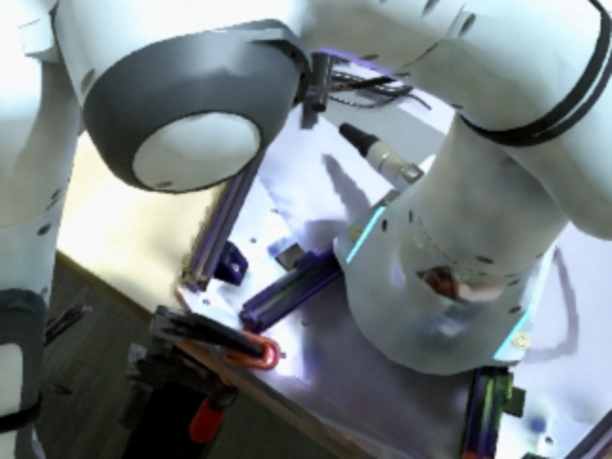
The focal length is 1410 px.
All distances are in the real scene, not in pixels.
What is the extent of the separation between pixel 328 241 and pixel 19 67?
56.7cm

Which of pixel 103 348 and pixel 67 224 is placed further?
pixel 103 348

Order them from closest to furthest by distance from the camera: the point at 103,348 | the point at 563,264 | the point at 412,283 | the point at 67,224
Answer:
the point at 412,283 → the point at 67,224 → the point at 563,264 → the point at 103,348

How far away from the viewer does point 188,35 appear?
27.65 inches

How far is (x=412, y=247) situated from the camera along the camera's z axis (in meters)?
1.116

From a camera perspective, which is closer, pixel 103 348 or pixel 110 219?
pixel 110 219

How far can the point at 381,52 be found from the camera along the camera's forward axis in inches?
30.98

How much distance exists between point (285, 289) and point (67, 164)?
0.429 m

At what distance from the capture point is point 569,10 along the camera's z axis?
2.761ft

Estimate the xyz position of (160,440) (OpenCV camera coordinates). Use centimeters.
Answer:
(-15.4, 22.3, 149.2)

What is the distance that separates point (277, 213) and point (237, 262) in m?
0.073

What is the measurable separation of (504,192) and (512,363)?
0.790ft

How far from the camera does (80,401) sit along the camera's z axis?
2039 millimetres

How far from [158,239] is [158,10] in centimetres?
55.6

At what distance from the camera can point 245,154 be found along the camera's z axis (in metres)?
0.734

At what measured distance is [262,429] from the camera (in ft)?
6.861

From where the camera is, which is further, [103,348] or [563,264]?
[103,348]

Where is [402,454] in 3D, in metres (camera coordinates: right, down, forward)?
(0.080, 0.186, 1.187)

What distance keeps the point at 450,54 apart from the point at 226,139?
15.9cm

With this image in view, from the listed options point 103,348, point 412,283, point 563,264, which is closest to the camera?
point 412,283

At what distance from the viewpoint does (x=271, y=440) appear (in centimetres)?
208.6

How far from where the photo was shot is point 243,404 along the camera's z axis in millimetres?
2104

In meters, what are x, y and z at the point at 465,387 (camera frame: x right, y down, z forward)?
(0.137, 0.137, 1.237)
